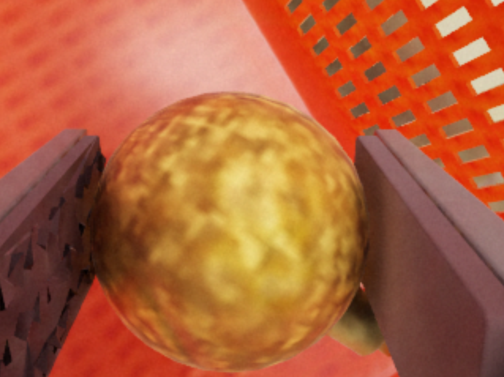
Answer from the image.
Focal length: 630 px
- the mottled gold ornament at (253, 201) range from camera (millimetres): 71
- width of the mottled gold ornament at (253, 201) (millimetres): 35
